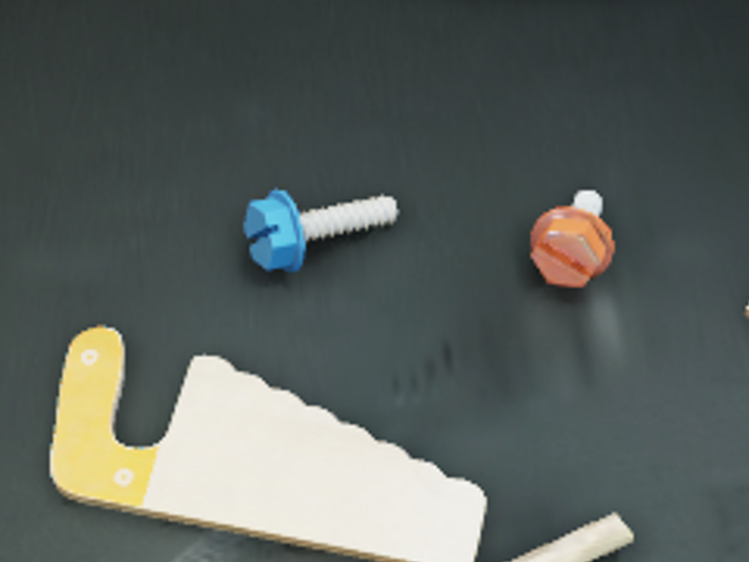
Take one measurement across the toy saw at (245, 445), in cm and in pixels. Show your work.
Actual span ~ 16.6 cm
Endpoints: (59, 408), (480, 492)
Span in the image = sqrt((480 - 59)**2 + (492 - 408)**2) = 429 px
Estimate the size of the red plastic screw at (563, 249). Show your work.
Actual span ~ 3.1 cm
Endpoints: (537, 265), (605, 224)
Span in the image = sqrt((605 - 537)**2 + (265 - 224)**2) = 79 px
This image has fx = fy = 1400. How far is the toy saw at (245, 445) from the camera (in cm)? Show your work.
Depth = focal length * actual span / span in the image = 1400 * 16.6 / 429 = 54.2 cm
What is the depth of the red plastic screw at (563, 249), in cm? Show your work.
Depth = focal length * actual span / span in the image = 1400 * 3.1 / 79 = 54.9 cm
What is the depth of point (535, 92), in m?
0.62
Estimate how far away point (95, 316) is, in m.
0.57
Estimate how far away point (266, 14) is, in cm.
64.9
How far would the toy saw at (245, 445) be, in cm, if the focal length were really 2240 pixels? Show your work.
Depth = focal length * actual span / span in the image = 2240 * 16.6 / 429 = 86.7 cm
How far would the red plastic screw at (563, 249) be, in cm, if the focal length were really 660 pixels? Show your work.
Depth = focal length * actual span / span in the image = 660 * 3.1 / 79 = 25.9 cm
